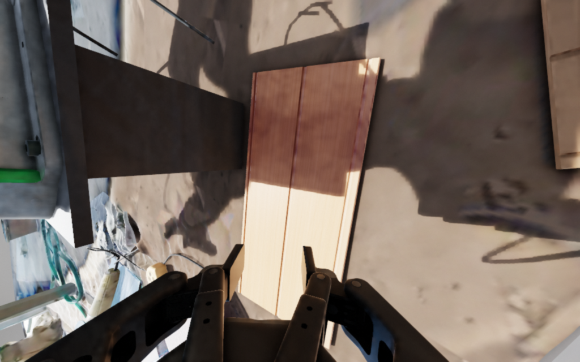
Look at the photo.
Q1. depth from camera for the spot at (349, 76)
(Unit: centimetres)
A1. 26.6 centimetres

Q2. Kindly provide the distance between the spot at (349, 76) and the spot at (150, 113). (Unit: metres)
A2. 0.269 metres

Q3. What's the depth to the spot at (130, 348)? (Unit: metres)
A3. 0.081 metres

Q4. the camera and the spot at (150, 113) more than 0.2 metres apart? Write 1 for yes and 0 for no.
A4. 1

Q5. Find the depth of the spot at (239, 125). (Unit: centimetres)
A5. 37.4 centimetres

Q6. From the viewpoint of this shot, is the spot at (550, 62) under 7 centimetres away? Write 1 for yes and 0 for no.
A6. 0

